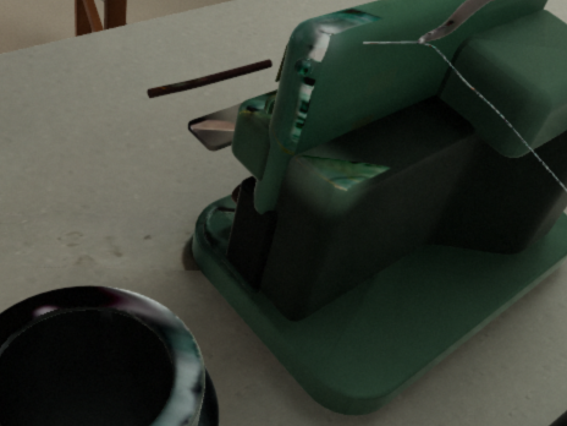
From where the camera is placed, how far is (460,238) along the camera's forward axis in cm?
46.9

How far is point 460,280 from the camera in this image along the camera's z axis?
459 millimetres

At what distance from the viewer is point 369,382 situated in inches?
15.49

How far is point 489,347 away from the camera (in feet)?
1.489

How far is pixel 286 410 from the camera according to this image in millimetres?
397

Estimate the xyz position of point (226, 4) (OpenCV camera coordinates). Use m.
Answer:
(-0.052, -0.197, 0.672)

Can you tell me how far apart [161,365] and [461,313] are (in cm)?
30.3

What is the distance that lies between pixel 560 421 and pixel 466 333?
9.7cm

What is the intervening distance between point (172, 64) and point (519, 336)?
0.350m

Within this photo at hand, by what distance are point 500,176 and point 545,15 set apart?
0.101 metres

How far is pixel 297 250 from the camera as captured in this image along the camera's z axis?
1.221 feet

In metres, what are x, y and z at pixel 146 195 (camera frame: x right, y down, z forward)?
(-0.093, -0.012, 0.488)

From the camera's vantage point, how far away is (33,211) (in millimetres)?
461

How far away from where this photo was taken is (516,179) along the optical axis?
0.428 metres
